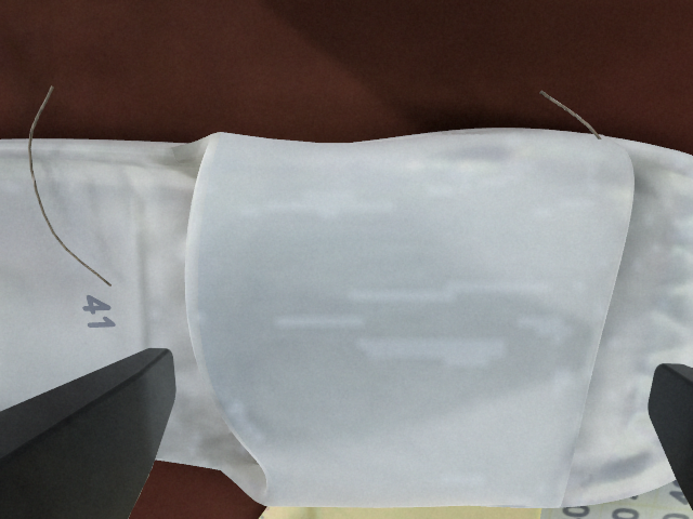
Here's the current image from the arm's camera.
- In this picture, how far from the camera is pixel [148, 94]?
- Around 14.3 centimetres
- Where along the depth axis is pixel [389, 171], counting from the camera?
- Around 10.2 centimetres
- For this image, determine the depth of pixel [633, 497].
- Around 16.8 centimetres
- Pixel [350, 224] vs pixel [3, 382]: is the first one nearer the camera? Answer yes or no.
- Yes
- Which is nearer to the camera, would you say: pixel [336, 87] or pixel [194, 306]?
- Pixel [194, 306]
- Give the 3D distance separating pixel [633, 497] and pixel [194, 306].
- Around 14.4 centimetres
